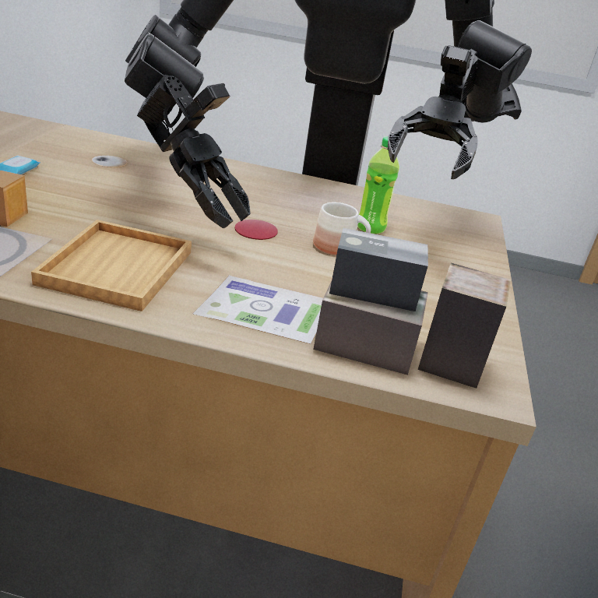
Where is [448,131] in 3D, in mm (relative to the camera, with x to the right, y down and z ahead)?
(275, -308, 1169)

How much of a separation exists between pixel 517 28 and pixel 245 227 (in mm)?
1855

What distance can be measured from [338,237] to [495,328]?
43.1cm

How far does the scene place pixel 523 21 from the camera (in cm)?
254.6

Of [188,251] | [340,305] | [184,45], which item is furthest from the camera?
[184,45]

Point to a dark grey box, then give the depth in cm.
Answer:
[355,277], 93.7 cm

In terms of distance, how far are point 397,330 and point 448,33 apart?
2098 mm

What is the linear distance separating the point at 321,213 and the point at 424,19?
1749 mm

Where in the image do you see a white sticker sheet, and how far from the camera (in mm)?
(276, 316), 1049 mm

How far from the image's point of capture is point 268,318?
1042mm

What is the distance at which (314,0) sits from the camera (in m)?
1.32

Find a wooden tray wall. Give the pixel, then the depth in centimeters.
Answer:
(172, 240), 118.4 centimeters

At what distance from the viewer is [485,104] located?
4.460ft

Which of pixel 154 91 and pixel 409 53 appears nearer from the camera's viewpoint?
pixel 154 91

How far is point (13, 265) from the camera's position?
3.519ft

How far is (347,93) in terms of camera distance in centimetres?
157.6

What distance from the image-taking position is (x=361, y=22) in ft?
4.36

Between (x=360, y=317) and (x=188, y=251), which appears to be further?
(x=188, y=251)

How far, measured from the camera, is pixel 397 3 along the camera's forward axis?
1.29 meters

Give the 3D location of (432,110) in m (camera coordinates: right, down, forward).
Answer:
(0.243, -0.343, 1.155)
